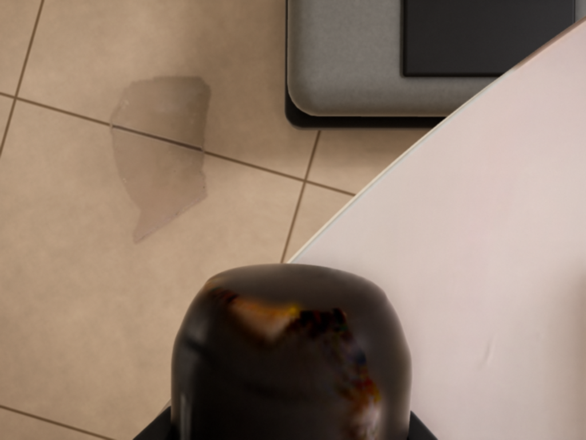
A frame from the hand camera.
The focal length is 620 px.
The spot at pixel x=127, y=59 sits 94.3 centimeters from the camera.
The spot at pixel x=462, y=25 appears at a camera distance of 72.2 centimeters.
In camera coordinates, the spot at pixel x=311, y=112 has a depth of 77.0 centimeters.
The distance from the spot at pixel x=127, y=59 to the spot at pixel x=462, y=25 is 50.2 centimeters.
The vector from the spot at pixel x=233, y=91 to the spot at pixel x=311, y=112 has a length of 21.2 centimeters.
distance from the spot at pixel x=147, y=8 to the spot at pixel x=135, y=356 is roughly 53.1 centimeters
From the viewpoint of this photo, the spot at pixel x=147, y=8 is 94.2 centimeters away.
